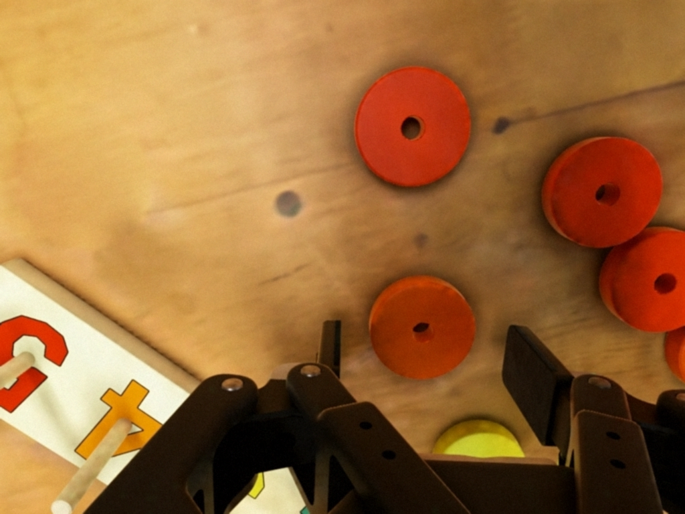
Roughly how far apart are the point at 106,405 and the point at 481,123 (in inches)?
6.63

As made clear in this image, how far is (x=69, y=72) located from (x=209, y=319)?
9.6 centimetres

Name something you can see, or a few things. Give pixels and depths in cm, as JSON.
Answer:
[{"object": "orange disc", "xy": [447, 351], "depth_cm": 17.2}, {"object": "red disc", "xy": [580, 223], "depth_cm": 16.0}]

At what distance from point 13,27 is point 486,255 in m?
0.18

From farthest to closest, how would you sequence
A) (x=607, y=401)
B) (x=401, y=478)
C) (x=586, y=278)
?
(x=586, y=278) → (x=607, y=401) → (x=401, y=478)

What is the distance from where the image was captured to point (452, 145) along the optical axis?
0.15 meters

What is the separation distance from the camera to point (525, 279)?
17.6 cm

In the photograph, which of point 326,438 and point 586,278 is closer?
point 326,438

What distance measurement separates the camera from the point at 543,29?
15.4 centimetres

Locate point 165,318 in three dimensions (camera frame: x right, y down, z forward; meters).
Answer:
(-0.067, 0.023, 0.180)

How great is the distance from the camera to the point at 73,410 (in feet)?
0.58

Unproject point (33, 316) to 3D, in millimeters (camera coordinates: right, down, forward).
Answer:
(-109, 21, 168)

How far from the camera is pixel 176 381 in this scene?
0.18 m

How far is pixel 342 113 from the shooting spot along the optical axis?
16.1 centimetres

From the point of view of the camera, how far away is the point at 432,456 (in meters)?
0.10

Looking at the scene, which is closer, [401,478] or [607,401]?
[401,478]

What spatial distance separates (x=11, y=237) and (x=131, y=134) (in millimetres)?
59

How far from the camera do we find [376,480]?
0.08 meters
